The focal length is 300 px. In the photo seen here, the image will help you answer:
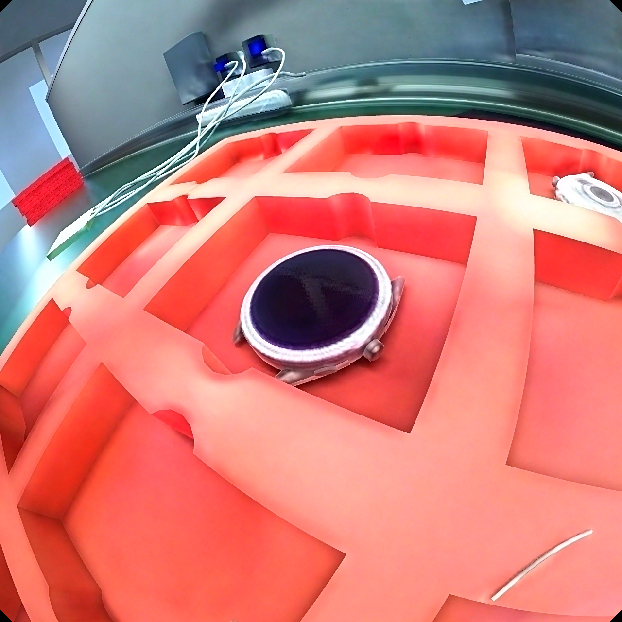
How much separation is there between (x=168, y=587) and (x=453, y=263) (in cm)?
12.0

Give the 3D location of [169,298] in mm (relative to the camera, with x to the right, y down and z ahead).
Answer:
(-46, -4, 88)

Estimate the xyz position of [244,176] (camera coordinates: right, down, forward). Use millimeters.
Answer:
(-31, -63, 128)

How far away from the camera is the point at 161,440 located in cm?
7.1

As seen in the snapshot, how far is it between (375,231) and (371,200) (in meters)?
0.012

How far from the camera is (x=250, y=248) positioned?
0.114m

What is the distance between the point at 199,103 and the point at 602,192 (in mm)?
799

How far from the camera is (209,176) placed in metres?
0.190

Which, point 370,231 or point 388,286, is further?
point 370,231

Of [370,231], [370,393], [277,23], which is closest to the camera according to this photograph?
[370,393]

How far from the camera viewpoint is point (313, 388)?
7.1 cm

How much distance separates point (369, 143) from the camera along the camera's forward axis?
0.145 metres

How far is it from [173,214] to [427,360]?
150mm

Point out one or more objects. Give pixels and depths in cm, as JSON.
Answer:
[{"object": "pale rectangular block", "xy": [75, 233], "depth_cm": 29.7}]

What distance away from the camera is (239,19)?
360 millimetres

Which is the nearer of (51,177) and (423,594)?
(423,594)

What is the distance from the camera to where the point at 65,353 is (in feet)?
0.371

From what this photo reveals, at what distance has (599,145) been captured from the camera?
3.18 inches
